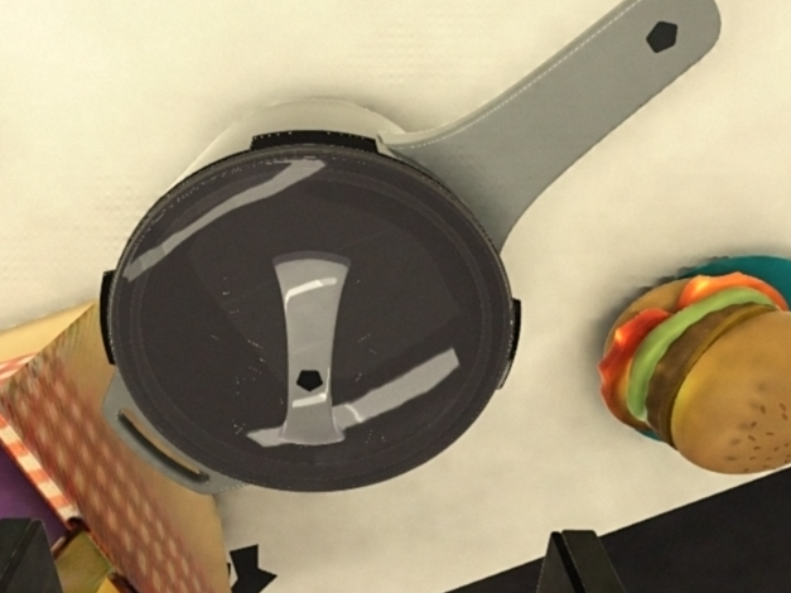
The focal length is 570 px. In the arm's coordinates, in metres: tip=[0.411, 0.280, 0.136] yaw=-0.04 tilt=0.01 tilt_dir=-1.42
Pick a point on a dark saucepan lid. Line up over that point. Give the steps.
Dark saucepan lid: pixel (350, 322)
Spot straight below the gripper: (305, 381)
Error right in the picture ≈ 0.012 m
Error up in the picture ≈ 0.011 m
Picture right, in the arm's axes = (cos(yaw), sin(yaw)) = (cos(-0.04), sin(-0.04)) = (0.999, -0.040)
Picture up, in the arm's axes = (-sin(yaw), cos(yaw)) = (0.040, 0.999)
Move = error right · picture right + error up · picture up = 0.012 · (0.999, -0.040) + 0.011 · (0.040, 0.999) = (0.012, 0.011) m
Target = tip + move = (0.411, 0.280) + (0.012, 0.011) = (0.423, 0.291) m
Length of the move = √(0.012² + 0.011²) = 0.016 m
Lined up before the move (within 0.02 m)? 0.016 < 0.02, so yes
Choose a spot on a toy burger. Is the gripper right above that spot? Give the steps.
Toy burger: pixel (707, 343)
Spot straight below the gripper: (305, 381)
Error right in the picture ≈ 0.141 m
Error up in the picture ≈ -0.027 m (as if seen from straight overhead; perspective puts the point's pixel above the landing spot)
Picture right, in the arm's axes = (cos(yaw), sin(yaw)) = (cos(-0.04), sin(-0.04)) = (0.999, -0.040)
Picture up, in the arm's axes = (-sin(yaw), cos(yaw)) = (0.040, 0.999)
Move = error right · picture right + error up · picture up = 0.141 · (0.999, -0.040) + (-0.027) · (0.040, 0.999) = (0.140, -0.033) m
Target = tip + move = (0.411, 0.280) + (0.140, -0.033) = (0.551, 0.247) m
Length of the move = √(0.140² + (-0.033)²) = 0.144 m
Lined up (within 0.02 m)? 0.144 ≥ 0.02, so no
